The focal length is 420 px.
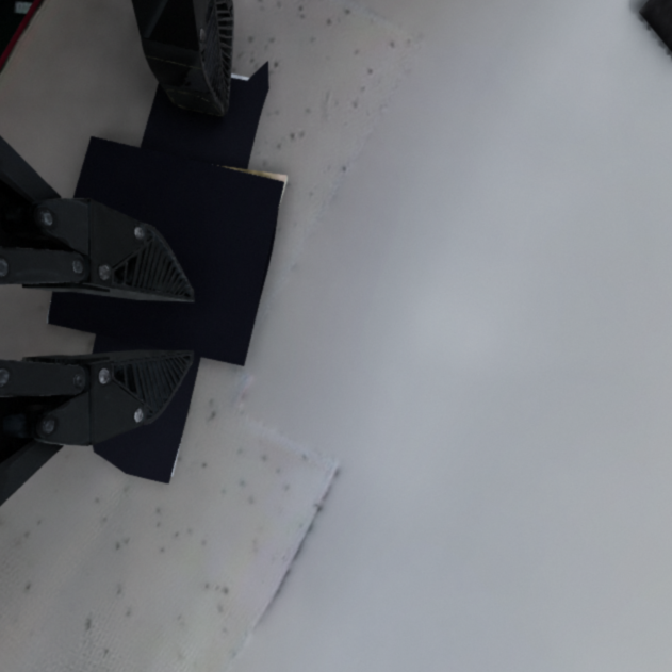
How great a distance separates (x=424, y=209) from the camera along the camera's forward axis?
0.774 ft

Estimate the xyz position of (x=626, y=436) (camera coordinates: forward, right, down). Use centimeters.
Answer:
(22.8, 15.7, 5.5)

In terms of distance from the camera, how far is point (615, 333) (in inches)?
9.20

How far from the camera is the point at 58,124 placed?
9.15 inches

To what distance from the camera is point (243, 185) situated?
0.222 m

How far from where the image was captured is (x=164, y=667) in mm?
207

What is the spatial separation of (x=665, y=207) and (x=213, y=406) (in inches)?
10.69

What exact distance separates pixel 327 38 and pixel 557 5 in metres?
0.133

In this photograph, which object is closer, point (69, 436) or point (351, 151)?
point (69, 436)

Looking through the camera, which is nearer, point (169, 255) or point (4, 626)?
point (169, 255)

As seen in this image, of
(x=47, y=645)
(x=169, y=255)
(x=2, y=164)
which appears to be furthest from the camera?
(x=47, y=645)

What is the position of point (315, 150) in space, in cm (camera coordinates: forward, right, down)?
(23.7, -1.1, -10.1)

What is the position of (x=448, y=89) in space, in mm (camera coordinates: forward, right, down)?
(243, 63, -137)

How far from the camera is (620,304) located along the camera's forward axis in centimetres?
23.5

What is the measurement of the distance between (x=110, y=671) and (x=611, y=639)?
0.261m

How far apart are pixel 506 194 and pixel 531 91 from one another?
0.202ft

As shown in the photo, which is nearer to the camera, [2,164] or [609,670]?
[2,164]

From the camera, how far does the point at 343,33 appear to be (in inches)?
9.61

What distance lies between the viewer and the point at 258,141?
0.774 ft

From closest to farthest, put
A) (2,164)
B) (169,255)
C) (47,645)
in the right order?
(2,164) → (169,255) → (47,645)

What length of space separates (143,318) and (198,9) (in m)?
0.137

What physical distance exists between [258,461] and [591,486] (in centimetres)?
17.8

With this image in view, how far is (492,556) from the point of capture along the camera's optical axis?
21.9 cm
